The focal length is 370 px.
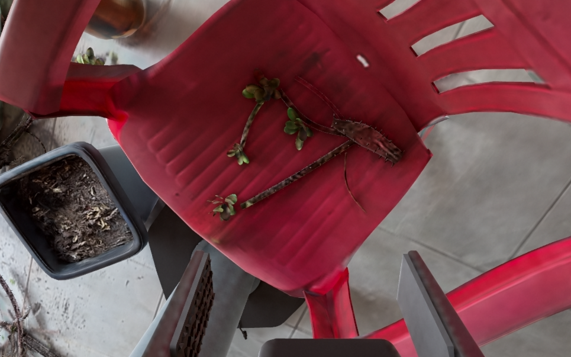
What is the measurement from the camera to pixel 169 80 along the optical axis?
549 mm

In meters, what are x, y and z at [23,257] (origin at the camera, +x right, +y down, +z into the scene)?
(-0.843, 0.256, 1.217)

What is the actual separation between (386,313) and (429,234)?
28.9cm

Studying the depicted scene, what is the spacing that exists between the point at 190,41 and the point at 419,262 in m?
0.49

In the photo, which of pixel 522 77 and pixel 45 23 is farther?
pixel 522 77

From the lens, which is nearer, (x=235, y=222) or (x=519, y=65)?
(x=519, y=65)

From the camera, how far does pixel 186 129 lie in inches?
22.62

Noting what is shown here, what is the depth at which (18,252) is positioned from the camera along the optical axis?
3.979 ft

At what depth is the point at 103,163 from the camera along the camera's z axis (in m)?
0.81

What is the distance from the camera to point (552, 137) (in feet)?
2.90

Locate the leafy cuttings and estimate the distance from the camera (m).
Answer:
[293,126], 0.560 m

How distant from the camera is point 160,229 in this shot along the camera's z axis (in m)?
1.07

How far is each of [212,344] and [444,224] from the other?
65.8 cm

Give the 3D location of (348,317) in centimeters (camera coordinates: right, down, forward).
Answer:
(9.2, 20.2, 54.4)

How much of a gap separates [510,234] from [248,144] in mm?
795

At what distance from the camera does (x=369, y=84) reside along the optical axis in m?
0.54

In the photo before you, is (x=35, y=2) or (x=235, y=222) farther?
(x=235, y=222)

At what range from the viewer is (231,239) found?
1.995 feet
